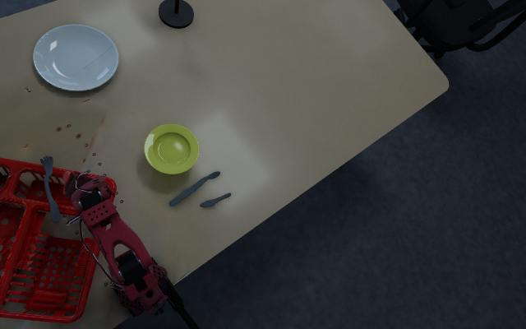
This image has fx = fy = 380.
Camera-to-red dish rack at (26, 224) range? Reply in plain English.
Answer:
Around 762 mm.
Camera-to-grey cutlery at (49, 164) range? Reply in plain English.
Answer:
Around 806 mm.
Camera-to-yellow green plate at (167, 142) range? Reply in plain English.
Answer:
Around 909 mm.
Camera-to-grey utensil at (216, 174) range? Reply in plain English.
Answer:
Around 960 mm.
